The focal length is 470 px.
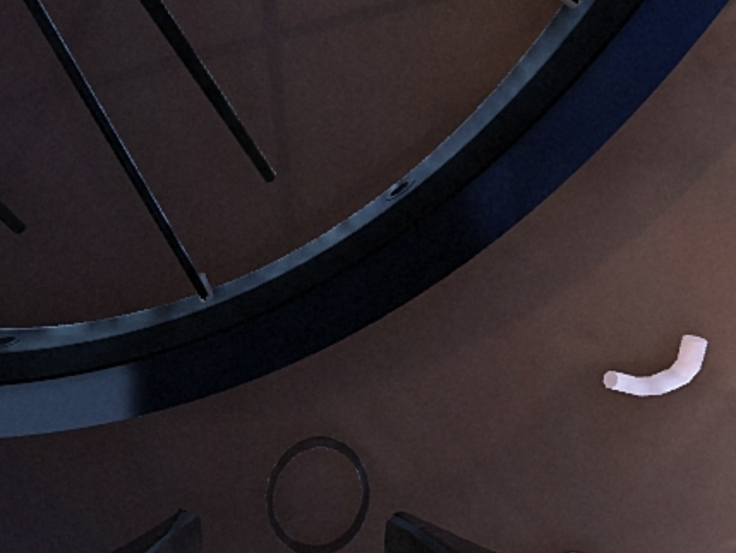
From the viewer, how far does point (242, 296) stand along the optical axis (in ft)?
0.270

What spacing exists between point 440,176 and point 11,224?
69 millimetres

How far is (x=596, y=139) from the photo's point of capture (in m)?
0.080

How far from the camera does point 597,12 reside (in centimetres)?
8.0

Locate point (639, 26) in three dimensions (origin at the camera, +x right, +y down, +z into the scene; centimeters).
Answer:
(3.7, -3.6, 7.7)

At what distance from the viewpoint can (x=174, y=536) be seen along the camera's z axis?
0.080 m

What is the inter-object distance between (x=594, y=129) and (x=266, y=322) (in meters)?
0.059

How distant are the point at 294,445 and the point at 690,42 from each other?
10.5cm

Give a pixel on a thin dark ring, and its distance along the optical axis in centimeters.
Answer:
(292,452), 11.5 centimeters

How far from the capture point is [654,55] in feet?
0.258

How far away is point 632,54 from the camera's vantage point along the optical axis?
7.8cm

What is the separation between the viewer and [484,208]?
0.263 ft

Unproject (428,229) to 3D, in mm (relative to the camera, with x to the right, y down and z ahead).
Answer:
(8, -8, 79)

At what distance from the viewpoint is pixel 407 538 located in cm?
9.9

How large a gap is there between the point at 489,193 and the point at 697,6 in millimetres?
38
